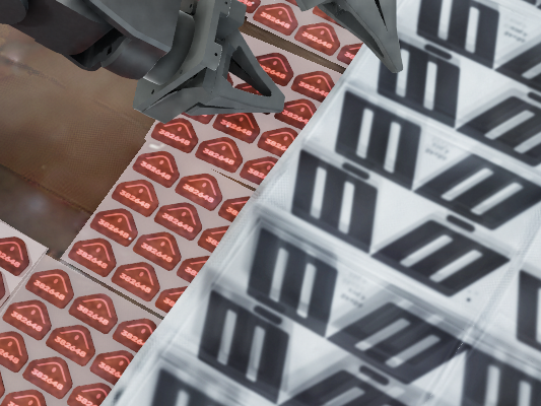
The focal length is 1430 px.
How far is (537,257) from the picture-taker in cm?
106.2

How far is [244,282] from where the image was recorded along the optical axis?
3.501 ft

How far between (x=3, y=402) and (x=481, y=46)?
0.467 metres

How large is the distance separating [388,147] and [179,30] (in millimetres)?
194

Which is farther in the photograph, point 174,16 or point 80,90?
point 80,90

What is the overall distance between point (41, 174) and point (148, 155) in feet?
0.281

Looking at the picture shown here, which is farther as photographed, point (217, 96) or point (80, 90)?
point (80, 90)

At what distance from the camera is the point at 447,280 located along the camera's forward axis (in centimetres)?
105.8

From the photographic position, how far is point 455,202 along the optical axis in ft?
3.565

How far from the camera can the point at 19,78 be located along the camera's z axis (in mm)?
1164

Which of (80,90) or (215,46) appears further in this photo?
(80,90)

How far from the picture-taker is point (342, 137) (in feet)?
3.673

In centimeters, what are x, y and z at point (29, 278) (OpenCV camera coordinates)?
(-18.2, 5.7, 108.0)

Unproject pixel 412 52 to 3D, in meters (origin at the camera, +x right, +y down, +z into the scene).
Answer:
(0.114, -0.121, 1.148)

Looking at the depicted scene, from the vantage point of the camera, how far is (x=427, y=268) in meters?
1.063

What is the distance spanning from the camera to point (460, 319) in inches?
41.05

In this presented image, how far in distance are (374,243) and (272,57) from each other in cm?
18.7
